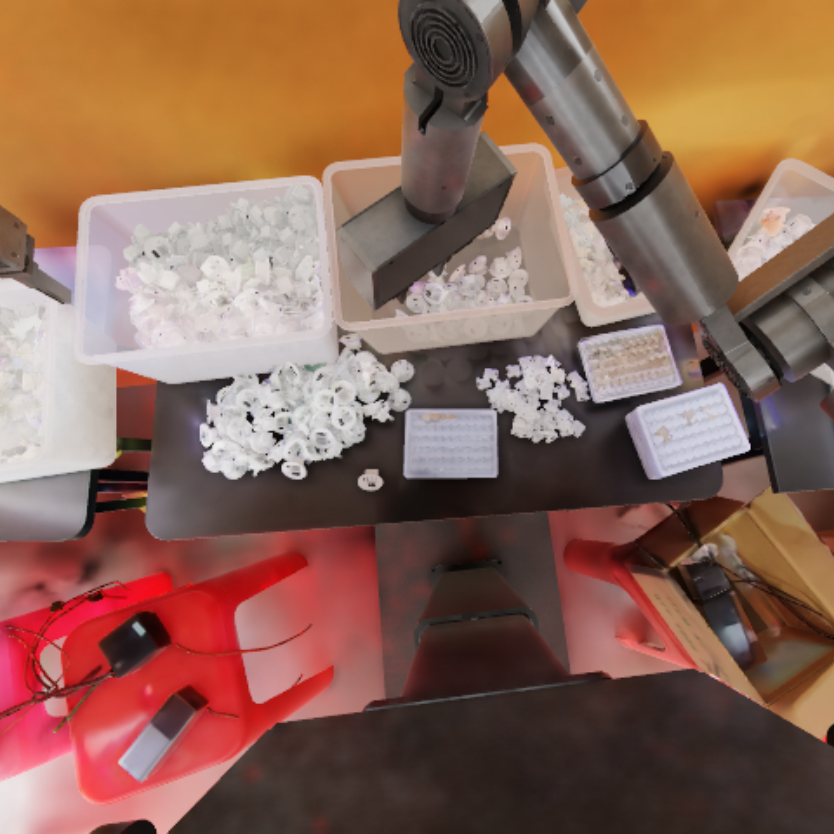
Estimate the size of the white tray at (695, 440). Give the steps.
Physical size ≈ 13.0 cm
Edges: (648, 442), (738, 415)
Size in pixels = √((738 - 648)² + (442 - 415)²) = 94 px
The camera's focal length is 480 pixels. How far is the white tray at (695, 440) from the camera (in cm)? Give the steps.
Depth = focal length × physical size / size in pixels = 480 × 13.0 / 94 = 66.4 cm
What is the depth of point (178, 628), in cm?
87.7
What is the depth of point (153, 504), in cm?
65.0
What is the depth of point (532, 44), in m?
0.245
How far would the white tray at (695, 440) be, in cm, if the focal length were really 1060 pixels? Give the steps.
Depth = focal length × physical size / size in pixels = 1060 × 13.0 / 94 = 146.6 cm
